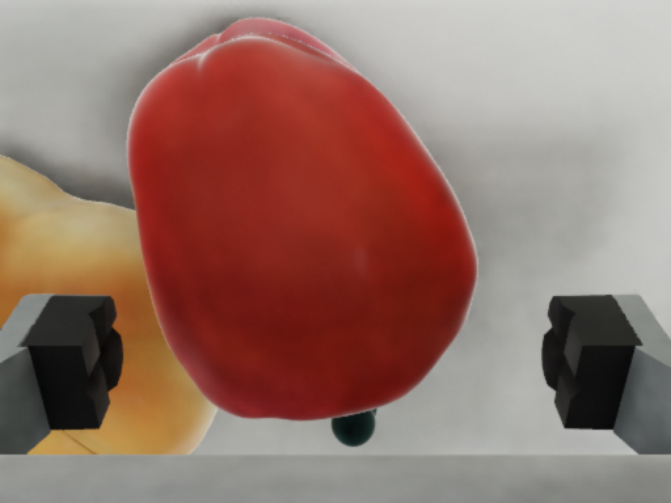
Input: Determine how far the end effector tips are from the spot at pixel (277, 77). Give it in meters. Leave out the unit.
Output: 0.05
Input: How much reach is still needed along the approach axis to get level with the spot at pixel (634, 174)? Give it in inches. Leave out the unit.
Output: 2
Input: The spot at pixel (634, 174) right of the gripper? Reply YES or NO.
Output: YES
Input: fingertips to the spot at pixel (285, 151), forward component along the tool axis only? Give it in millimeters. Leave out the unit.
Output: 13
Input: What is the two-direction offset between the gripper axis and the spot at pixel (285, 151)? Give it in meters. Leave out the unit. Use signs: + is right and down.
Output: [-0.01, -0.03]
